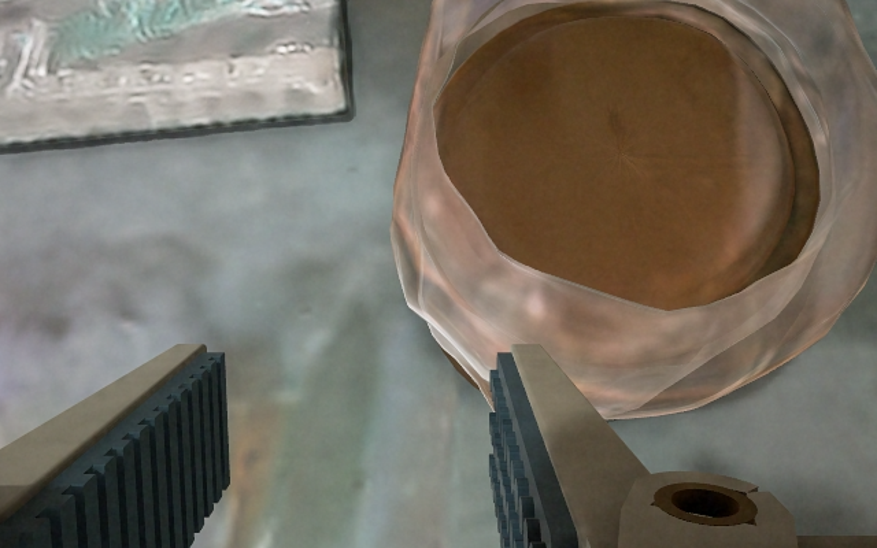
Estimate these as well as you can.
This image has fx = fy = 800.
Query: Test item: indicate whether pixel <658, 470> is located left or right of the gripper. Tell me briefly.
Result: right
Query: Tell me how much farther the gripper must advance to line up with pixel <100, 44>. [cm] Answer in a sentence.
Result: Pixel <100, 44> is 22.2 cm ahead.
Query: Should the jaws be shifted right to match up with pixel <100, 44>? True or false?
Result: False
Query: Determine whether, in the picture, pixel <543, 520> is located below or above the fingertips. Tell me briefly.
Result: Pixel <543, 520> appears below the fingertips in the picture.
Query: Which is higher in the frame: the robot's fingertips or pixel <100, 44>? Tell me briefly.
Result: In the frame, pixel <100, 44> appears higher than the robot's fingertips.
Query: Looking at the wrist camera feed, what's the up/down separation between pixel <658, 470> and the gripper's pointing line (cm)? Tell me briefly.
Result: Should be 7.3 cm down.
